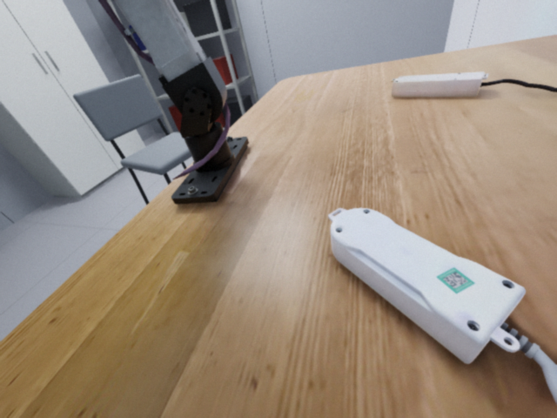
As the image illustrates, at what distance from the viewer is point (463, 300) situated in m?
0.14

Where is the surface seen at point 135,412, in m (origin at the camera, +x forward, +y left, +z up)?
(0.160, 0.096, -0.137)

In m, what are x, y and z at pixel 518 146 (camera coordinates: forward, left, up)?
(0.307, -0.309, 0.080)

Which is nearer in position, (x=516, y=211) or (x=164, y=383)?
(x=164, y=383)

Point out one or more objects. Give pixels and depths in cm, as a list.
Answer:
- white power strip [452,288]: 15.0 cm
- black cord [509,81]: 42.4 cm

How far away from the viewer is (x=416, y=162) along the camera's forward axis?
324 millimetres

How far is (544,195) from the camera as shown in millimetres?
237

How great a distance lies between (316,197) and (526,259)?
197 millimetres

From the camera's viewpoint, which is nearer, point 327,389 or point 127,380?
point 327,389

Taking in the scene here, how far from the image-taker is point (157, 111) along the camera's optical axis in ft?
5.07

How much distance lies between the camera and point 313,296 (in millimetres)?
200

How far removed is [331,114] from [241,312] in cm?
46.8

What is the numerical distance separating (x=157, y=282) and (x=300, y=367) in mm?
166

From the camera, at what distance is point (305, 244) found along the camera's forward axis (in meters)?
0.25

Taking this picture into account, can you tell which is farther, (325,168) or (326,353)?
(325,168)

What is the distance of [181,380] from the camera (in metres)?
0.17

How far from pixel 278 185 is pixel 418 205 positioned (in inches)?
7.02

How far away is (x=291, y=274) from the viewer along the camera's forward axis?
0.727 ft
